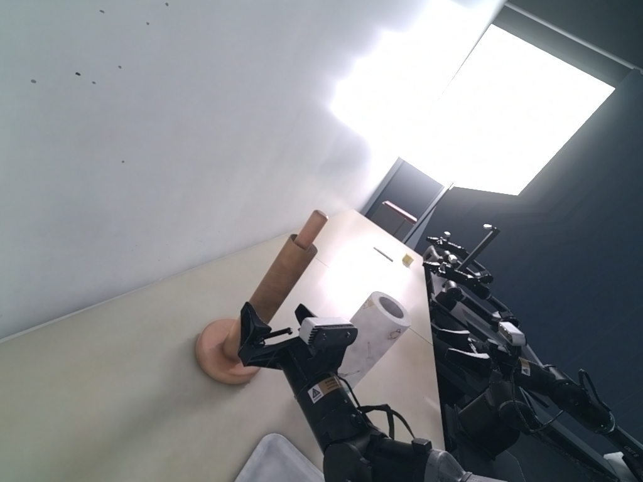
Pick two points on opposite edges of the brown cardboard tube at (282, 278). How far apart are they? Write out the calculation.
Real size ≈ 4.8 cm
Opposite edges: (268, 269), (294, 286)
Apparent size = √((294 - 268)² + (286 - 269)²) = 31 px
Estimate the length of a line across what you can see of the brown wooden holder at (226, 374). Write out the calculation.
Real size ≈ 12.0 cm
Opposite edges: (208, 324), (239, 383)
Apparent size = √((239 - 208)² + (383 - 324)²) = 67 px
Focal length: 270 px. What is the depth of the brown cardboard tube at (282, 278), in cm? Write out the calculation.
Depth = focal length · real size / apparent size = 270 · 4.8 / 31 = 41.8 cm
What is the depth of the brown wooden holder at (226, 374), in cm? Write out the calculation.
Depth = focal length · real size / apparent size = 270 · 12.0 / 67 = 48.4 cm
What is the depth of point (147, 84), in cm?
29.9
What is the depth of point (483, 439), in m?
0.592
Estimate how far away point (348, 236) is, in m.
1.555
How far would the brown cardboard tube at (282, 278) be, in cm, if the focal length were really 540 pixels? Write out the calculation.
Depth = focal length · real size / apparent size = 540 · 4.8 / 31 = 83.6 cm
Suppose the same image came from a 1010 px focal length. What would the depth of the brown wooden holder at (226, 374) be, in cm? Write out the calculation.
Depth = focal length · real size / apparent size = 1010 · 12.0 / 67 = 180.9 cm
